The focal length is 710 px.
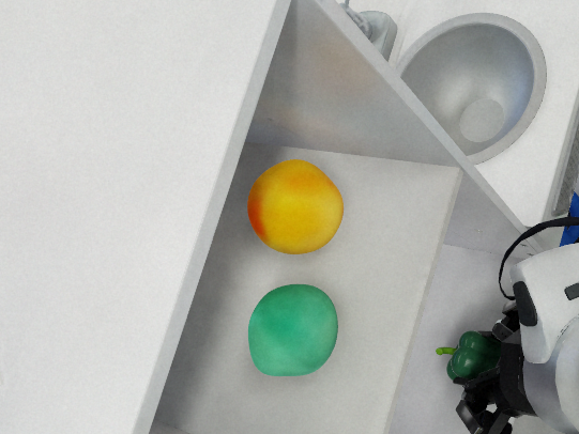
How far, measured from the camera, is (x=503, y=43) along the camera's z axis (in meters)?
0.707

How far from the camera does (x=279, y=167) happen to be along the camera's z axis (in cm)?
49.9

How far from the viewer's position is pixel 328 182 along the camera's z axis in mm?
497

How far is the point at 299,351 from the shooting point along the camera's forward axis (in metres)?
0.443

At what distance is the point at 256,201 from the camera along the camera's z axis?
1.611 feet

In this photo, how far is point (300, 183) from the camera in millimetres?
487

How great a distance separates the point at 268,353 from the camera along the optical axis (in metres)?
0.446

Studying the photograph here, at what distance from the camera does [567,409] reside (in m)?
0.406
